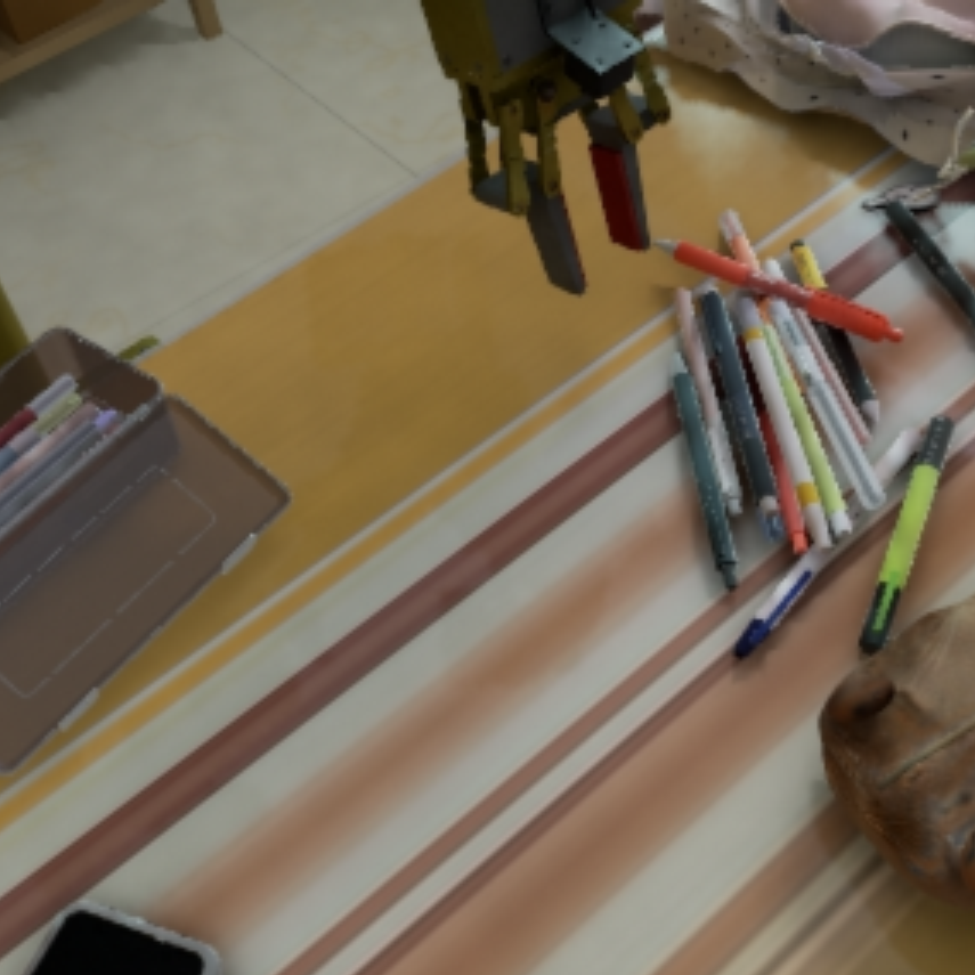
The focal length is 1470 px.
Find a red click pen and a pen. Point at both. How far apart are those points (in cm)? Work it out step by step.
Red click pen: pixel (880, 326), depth: about 73.2 cm
Pen: pixel (66, 405), depth: about 75.1 cm
Offset across the image: about 41.2 cm
Depth offset = 75.1 - 73.2 = 1.9 cm
Distance = sqrt(offset across the image^2 + depth offset^2) = sqrt(41.2^2 + 1.9^2) = 41.2 cm
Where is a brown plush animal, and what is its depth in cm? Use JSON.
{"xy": [963, 716], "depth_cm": 55.7}
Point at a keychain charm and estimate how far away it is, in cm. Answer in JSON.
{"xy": [973, 155], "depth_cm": 77.1}
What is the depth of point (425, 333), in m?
0.789
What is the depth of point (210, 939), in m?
0.584
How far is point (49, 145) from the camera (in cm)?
219.5
